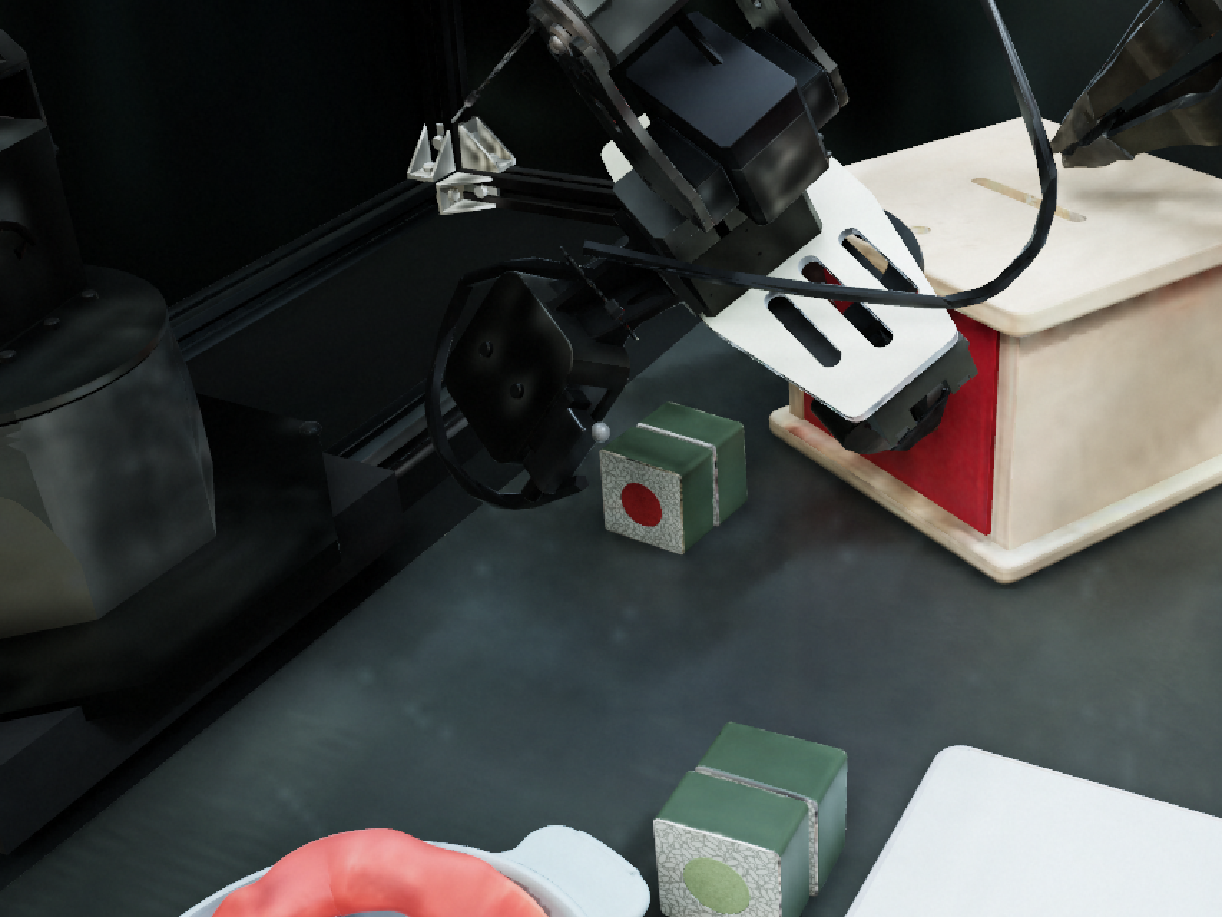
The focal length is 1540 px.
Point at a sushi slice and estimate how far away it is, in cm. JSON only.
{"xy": [699, 841], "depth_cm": 40.5}
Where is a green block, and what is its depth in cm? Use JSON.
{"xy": [659, 497], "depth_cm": 57.3}
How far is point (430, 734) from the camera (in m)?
0.496
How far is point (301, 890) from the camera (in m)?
0.357
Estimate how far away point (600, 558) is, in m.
0.581
